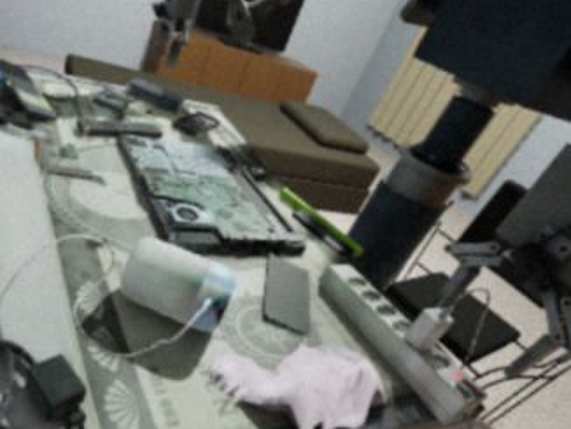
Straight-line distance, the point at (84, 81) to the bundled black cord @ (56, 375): 87 centimeters.
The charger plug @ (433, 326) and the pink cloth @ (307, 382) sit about 19 centimeters from each other.
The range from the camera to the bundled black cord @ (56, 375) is 32 centimeters.
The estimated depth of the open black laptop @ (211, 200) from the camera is 70 centimeters.
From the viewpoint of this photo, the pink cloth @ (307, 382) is 43 centimeters away.
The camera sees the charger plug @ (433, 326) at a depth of 54 centimeters.
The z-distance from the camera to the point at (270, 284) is 60 centimeters.
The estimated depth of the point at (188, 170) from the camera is 77 centimeters.
